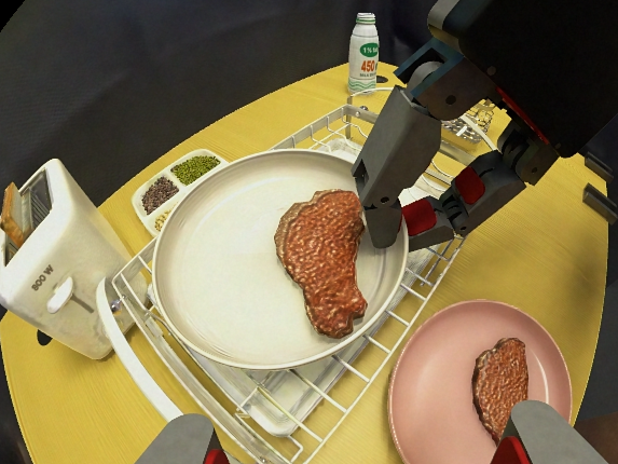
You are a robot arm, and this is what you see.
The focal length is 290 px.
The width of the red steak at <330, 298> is two inches.
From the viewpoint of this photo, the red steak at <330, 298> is eight inches away.
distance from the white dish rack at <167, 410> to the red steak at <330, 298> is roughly five inches
